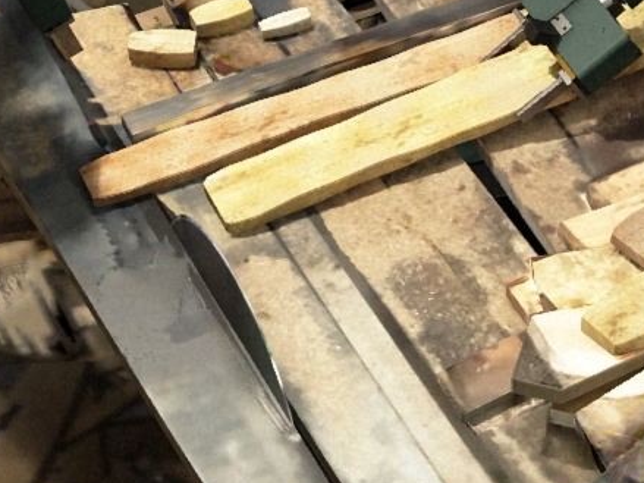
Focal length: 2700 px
measured depth of the yellow wood slat at column 508, row 87	3.1 metres
the surface at column 203, row 379 distance from viewpoint	2.9 metres
distant one of the surface at column 11, row 244, the surface at column 277, row 419	The surface at column 11, row 244
estimated depth of the surface at column 248, row 154	3.1 metres
range to the surface at column 241, row 288	2.9 metres
depth to the surface at column 292, row 19	3.3 metres
depth to the surface at column 351, row 100	3.2 metres
